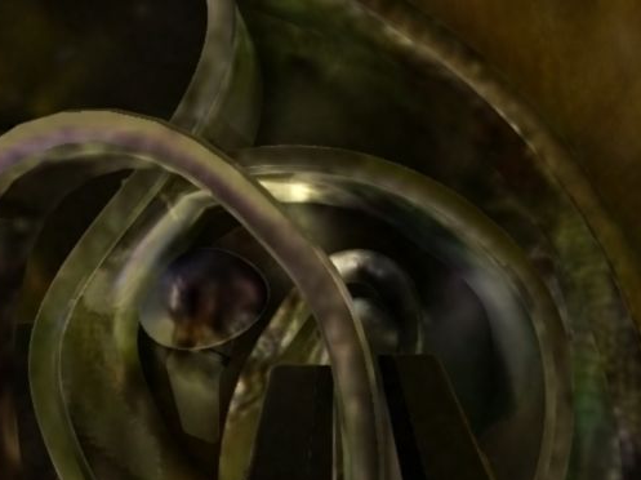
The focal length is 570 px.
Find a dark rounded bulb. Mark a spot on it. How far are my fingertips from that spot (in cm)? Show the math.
Where the fingertips would meet: pixel (355, 422), depth ≈ 7.6 cm
Dark rounded bulb: pixel (235, 298), depth ≈ 14.1 cm
Ahead = object depth - fingertip depth = 14.1 - 7.6 = 6.5 cm
Right of the fingertips ≈ -2.7 cm
Down from the fingertips ≈ -1.8 cm
Distance = √(ahead² + right² + down²) = √(6.5² + (-2.7)² + (-1.8)²) = 7.3 cm
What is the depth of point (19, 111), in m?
0.144
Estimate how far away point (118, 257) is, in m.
0.117
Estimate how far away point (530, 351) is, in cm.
12.0
